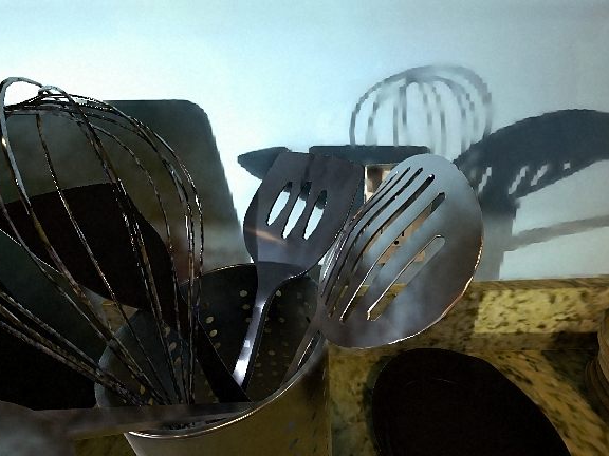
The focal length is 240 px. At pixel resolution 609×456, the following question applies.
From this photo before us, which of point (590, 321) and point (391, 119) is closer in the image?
point (391, 119)

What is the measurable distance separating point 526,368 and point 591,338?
98mm

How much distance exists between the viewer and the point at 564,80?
191 millimetres

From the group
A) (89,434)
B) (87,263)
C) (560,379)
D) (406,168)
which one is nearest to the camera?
(89,434)

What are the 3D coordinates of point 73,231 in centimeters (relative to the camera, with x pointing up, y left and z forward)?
(-0.2, 14.1, 15.9)

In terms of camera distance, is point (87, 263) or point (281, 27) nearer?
point (87, 263)

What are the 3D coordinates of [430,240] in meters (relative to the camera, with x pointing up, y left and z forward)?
(-0.004, -0.047, 0.083)

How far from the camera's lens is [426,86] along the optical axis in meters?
0.20

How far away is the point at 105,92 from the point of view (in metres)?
0.23

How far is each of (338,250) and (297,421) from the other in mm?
88

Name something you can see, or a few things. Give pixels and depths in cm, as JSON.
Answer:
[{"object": "slotted steel spoon", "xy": [462, 247], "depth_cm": 7.4}, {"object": "metal slotted turner", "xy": [273, 268], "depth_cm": 18.7}]

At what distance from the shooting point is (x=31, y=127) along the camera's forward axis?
0.807 ft

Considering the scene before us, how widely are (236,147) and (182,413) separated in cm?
20.6

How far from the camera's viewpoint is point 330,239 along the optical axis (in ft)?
0.56

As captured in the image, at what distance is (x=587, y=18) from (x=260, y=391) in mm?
453

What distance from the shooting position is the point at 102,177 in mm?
261

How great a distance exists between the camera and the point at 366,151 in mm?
228

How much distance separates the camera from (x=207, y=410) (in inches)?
4.91
